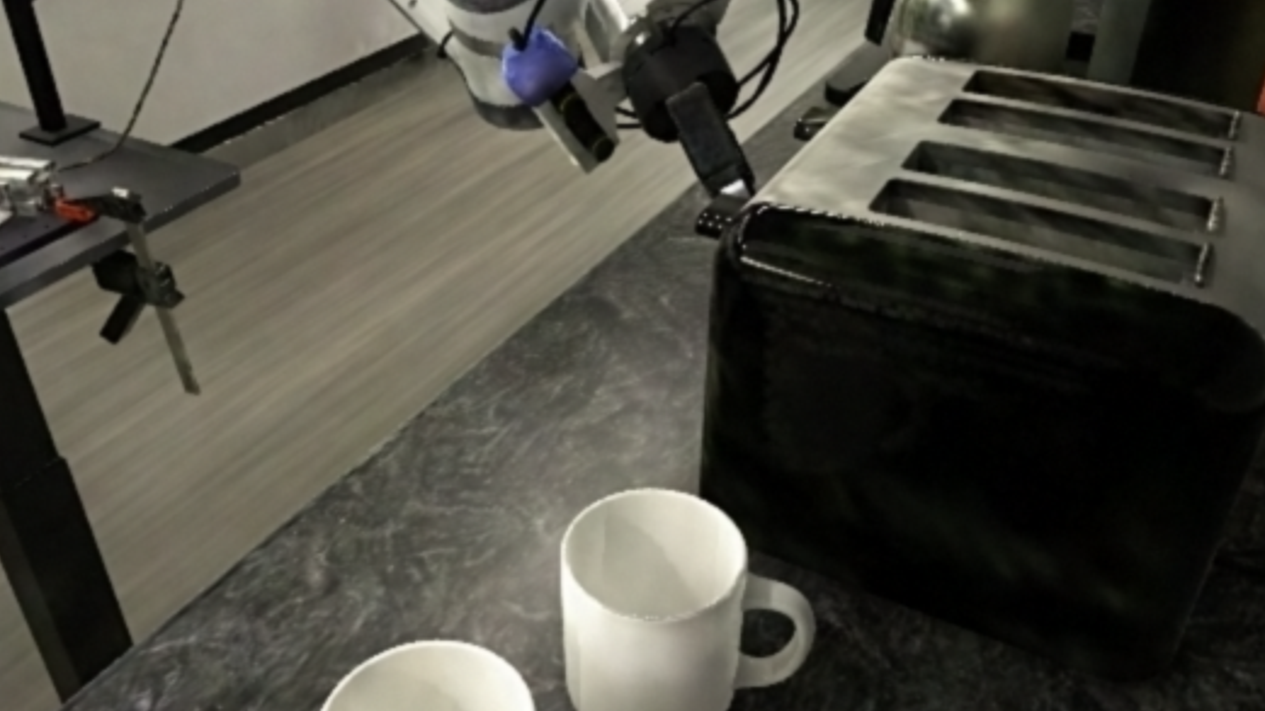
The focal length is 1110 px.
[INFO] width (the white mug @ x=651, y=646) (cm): 10.0
